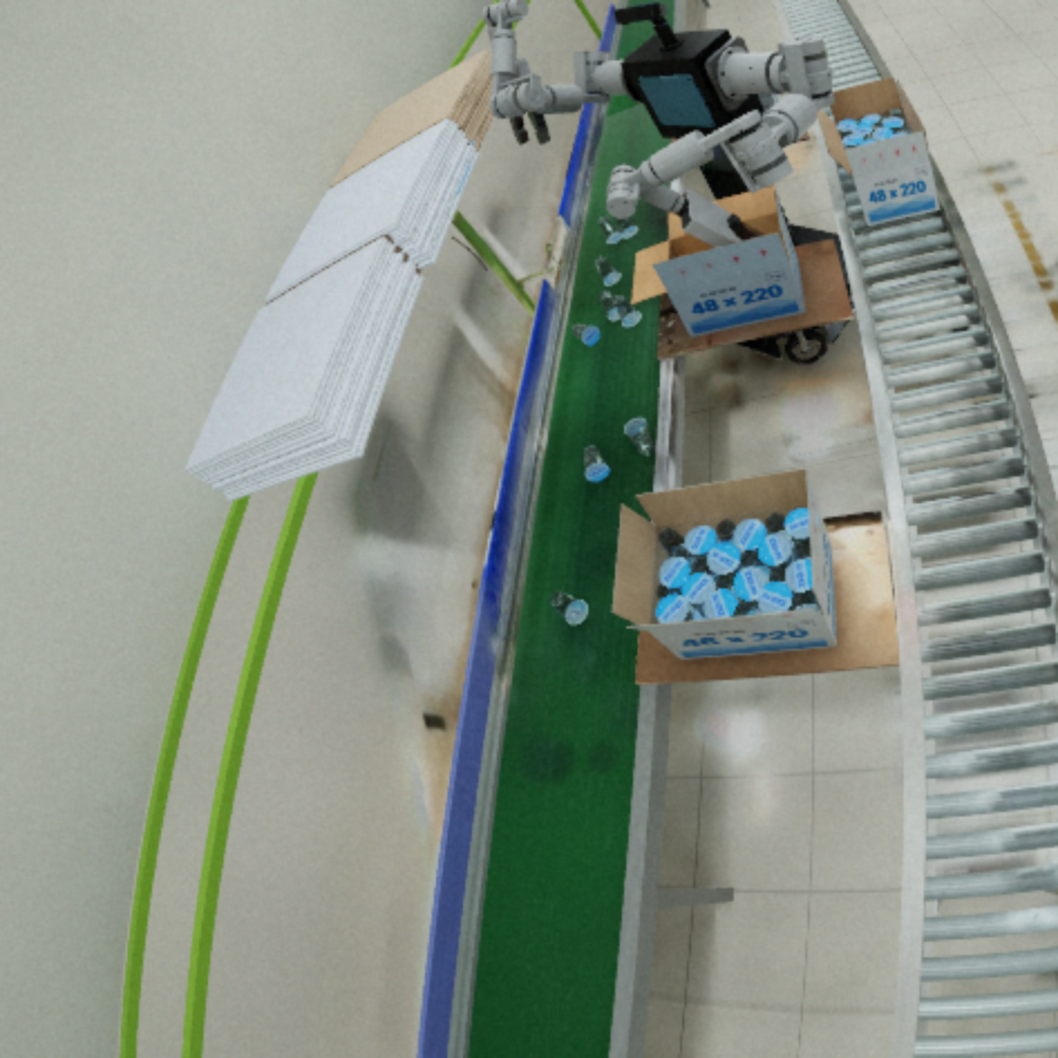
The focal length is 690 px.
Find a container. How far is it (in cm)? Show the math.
Position in the image: (754, 533)
Opposite edges: (615, 576), (831, 556)
Size in pixels = √((831 − 615)² + (576 − 556)²) = 217 px
Actual size ≈ 40.2 cm
Depth = focal length × actual size ÷ size in pixels = 690 × 40.2 ÷ 217 = 127.8 cm
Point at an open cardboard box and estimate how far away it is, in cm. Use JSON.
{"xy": [678, 262], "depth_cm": 153.7}
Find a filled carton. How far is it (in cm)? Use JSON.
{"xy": [893, 148], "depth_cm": 146.1}
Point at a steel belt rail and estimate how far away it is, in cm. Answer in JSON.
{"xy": [629, 967], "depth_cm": 110.0}
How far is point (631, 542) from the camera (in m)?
1.243
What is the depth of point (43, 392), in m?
1.133
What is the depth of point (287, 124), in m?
1.839
